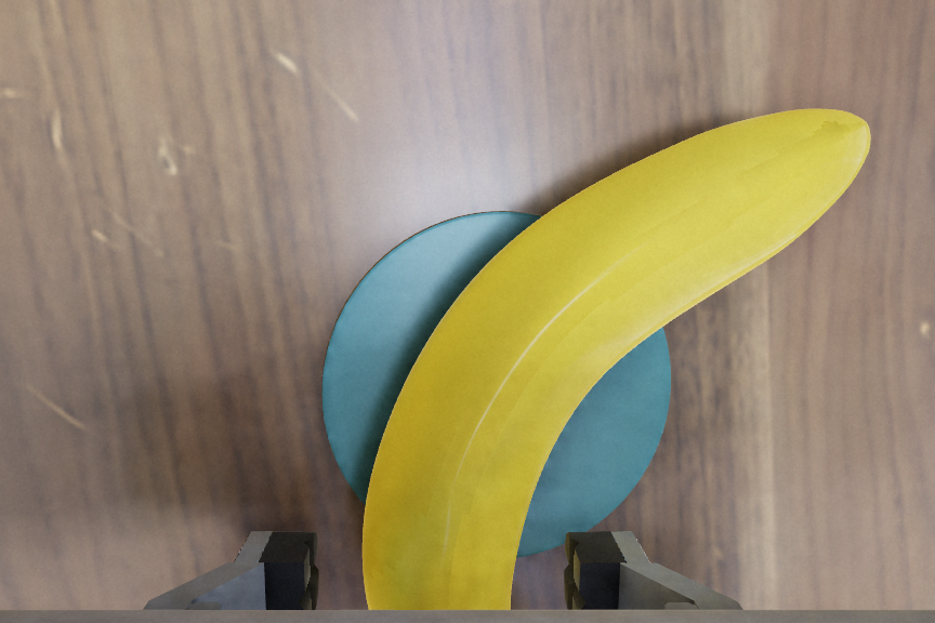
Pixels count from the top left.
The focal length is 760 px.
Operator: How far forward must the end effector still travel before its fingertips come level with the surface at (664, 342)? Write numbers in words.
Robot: twenty-four millimetres
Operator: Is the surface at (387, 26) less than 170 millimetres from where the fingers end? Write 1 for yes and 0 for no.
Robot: 1
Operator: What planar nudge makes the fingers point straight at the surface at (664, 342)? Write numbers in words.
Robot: right: fifty-seven millimetres and up: forty-six millimetres
